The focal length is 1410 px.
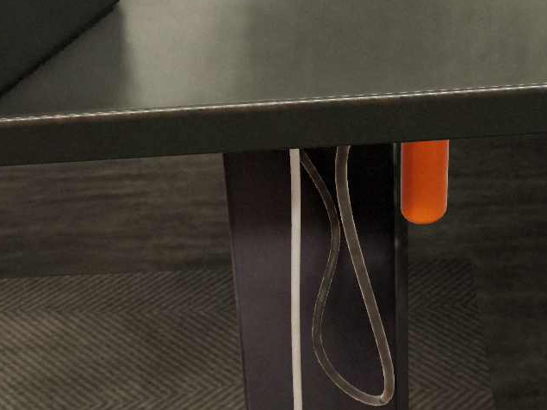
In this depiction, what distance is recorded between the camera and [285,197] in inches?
28.51

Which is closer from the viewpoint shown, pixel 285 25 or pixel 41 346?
pixel 285 25

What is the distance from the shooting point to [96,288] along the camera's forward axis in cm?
169.2

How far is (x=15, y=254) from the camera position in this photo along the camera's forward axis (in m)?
1.76

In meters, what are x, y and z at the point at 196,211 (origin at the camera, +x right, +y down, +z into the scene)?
(-0.099, 0.008, 1.818)

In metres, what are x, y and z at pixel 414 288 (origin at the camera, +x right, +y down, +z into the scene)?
(0.166, 0.097, 1.653)

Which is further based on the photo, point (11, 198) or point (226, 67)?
point (11, 198)

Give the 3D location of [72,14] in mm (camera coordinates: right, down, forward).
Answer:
(-61, -58, 429)

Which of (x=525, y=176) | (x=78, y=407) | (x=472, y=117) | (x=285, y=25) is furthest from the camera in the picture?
(x=525, y=176)

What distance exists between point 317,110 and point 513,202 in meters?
1.42

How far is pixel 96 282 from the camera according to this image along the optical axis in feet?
5.58

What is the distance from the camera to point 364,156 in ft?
2.33

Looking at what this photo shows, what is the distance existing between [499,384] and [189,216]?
495mm

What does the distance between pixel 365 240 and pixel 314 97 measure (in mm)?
347

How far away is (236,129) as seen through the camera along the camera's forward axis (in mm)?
400

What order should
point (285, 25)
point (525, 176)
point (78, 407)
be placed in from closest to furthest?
point (285, 25) → point (78, 407) → point (525, 176)

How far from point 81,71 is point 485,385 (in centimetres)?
114.6

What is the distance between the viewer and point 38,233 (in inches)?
70.84

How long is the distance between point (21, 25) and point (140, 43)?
0.130 ft

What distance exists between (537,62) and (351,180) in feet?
1.04

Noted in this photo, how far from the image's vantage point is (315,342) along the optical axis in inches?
27.58

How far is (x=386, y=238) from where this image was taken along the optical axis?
73.6 cm

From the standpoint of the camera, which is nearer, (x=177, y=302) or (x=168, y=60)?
(x=168, y=60)
